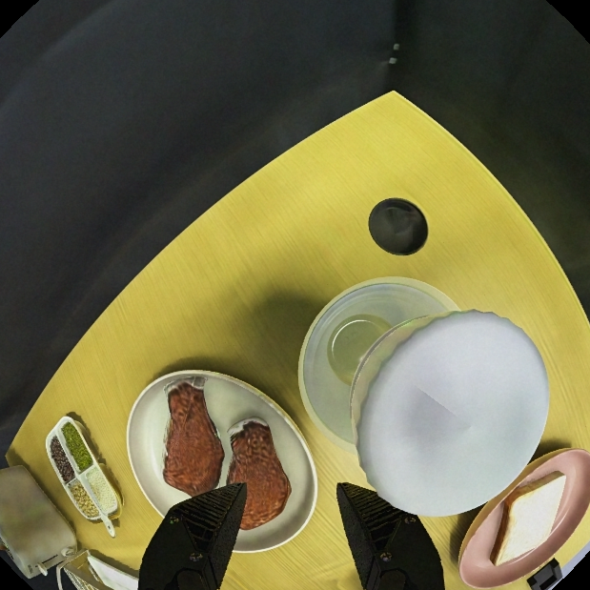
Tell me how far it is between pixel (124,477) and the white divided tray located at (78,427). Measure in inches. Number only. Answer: 3.7
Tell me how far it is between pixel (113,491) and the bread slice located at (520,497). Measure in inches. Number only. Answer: 19.5
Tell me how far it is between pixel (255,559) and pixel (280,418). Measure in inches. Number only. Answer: 8.3
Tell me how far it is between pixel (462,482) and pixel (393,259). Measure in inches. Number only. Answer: 9.2
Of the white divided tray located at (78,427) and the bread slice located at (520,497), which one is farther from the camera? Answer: white divided tray
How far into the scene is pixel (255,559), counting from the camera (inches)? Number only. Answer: 8.3
